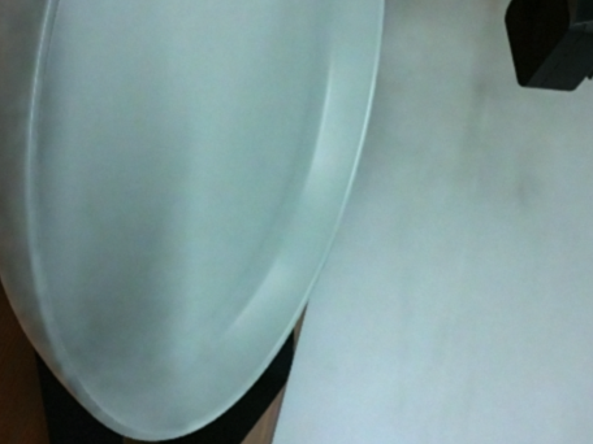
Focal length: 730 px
**Question:** Does the spot at (x=463, y=21) sit beyond the 20 inches mark from the camera? Answer in JSON.
**Answer:** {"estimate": true}

**Question:** Does the light blue white plate @ (x=207, y=149) sit beyond the 20 inches mark from the camera? Answer in JSON.
**Answer:** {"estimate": false}

**Question:** Does the spot at (x=224, y=323) sit beyond the 4.5 inches mark from the camera? Answer in JSON.
**Answer:** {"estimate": true}

